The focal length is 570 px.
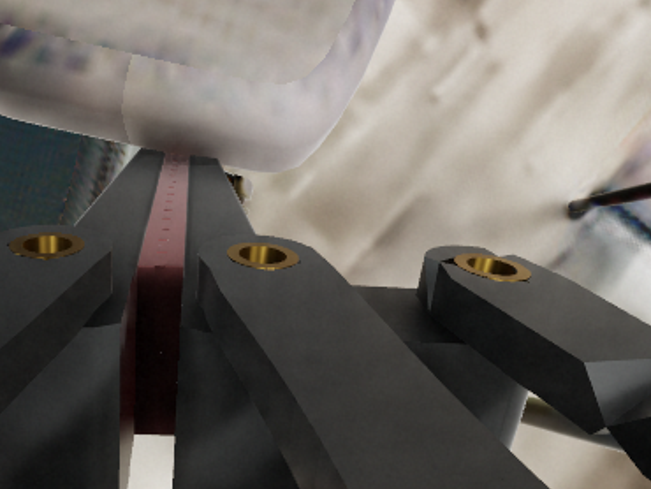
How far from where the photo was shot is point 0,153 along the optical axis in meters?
0.27

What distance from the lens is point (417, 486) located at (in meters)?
0.03

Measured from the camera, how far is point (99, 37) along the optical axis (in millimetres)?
86

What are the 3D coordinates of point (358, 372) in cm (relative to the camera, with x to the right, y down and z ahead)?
(0.1, 0.7, 3.2)

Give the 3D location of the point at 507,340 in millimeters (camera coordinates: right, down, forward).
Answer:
(12, 7, 43)

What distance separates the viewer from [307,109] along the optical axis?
0.309 ft

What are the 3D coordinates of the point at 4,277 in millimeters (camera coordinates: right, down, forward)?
(-23, 2, 37)

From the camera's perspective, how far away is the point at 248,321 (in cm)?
3.6

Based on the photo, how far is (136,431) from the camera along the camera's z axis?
62 millimetres

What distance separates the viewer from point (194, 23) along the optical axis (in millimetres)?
90

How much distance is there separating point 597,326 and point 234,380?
1.02 inches

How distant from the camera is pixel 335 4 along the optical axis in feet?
0.32

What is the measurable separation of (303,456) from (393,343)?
1.0cm

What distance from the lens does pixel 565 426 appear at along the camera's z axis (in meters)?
0.54
